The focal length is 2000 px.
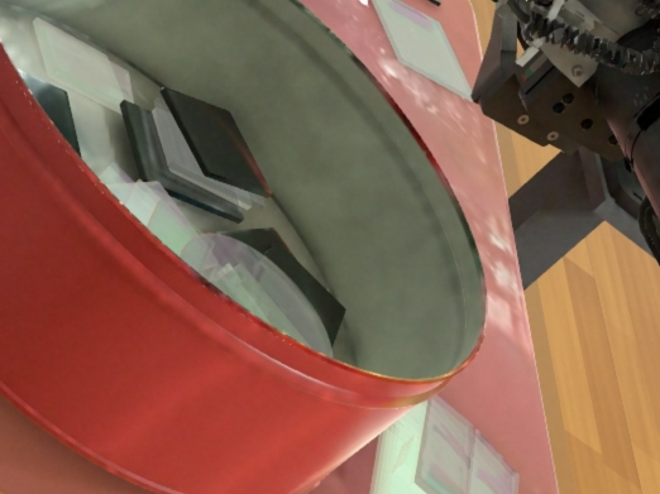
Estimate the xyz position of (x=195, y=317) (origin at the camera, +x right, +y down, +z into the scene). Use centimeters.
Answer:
(-4.7, 2.5, 69.3)

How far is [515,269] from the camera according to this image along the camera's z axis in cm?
113.2

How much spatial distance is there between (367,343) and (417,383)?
0.495 feet

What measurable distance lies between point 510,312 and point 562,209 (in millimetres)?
337

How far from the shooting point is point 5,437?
75.2 centimetres

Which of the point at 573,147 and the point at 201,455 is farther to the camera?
the point at 573,147

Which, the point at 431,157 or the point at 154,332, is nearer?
the point at 154,332

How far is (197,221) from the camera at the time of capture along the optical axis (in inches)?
34.72

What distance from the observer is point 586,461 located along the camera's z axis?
241.3cm

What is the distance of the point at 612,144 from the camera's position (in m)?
0.91

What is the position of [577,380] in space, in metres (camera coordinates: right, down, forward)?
(0.315, 0.171, 2.552)

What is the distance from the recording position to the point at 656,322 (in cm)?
288.6

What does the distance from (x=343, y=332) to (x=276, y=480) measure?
150 mm

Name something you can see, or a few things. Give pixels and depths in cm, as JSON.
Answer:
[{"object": "greenish tile", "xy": [422, 37], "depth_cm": 126.4}]

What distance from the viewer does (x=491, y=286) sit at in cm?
109.3

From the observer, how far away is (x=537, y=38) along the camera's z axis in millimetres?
806

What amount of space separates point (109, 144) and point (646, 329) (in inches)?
80.72

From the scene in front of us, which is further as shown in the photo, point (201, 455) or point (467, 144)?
point (467, 144)
